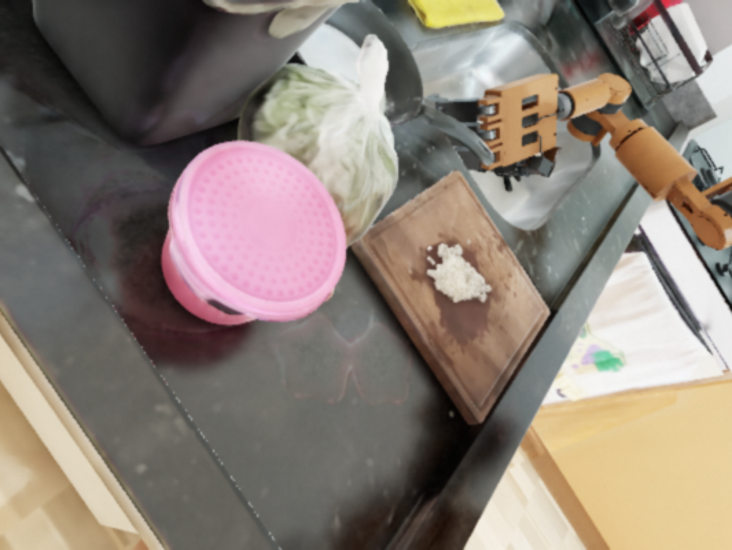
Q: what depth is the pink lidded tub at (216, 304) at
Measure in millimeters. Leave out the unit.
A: 299
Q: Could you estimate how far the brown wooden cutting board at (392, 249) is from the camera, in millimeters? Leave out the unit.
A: 517
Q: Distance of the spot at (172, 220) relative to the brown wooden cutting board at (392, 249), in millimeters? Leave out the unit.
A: 265
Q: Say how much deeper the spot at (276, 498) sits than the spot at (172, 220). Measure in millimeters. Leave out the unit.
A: 65
